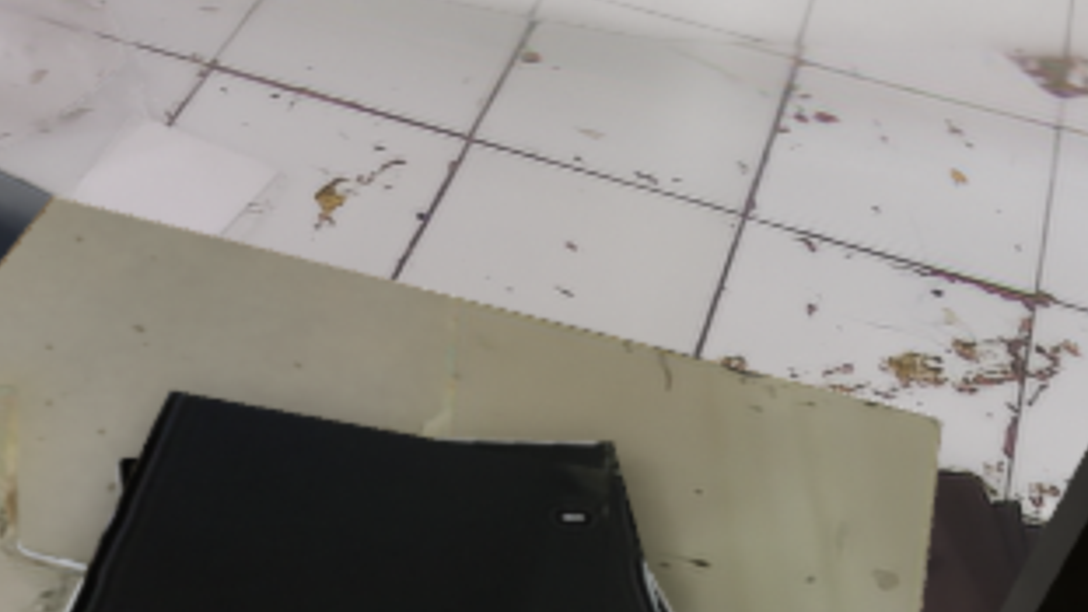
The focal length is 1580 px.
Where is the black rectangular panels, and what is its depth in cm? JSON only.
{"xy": [260, 512], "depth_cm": 38.3}
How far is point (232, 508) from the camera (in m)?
0.383
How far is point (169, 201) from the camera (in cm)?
159.7
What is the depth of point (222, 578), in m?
0.369
